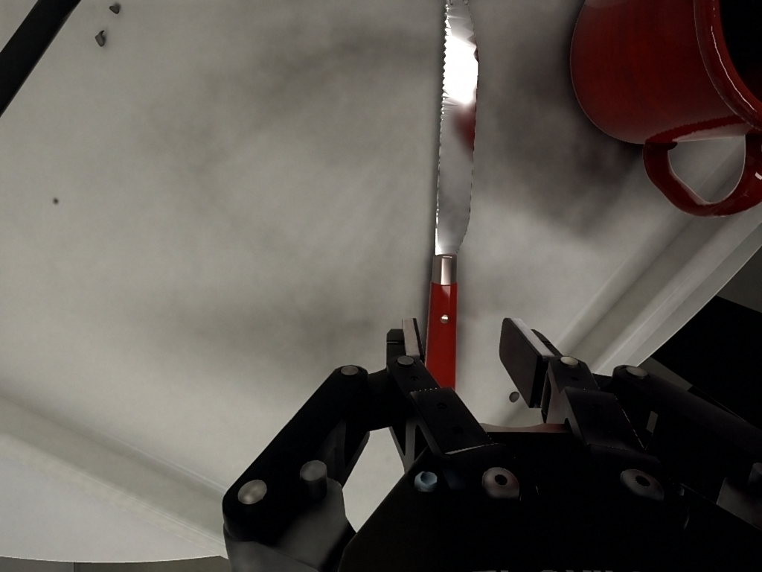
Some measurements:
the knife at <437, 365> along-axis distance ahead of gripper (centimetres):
2.0
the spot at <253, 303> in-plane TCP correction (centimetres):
left by 10.4, up by 0.4
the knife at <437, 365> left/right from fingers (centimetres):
left by 0.5
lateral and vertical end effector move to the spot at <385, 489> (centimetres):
left by 3.2, down by 12.2
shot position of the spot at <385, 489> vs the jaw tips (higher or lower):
lower
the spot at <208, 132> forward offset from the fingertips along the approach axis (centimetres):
3.3
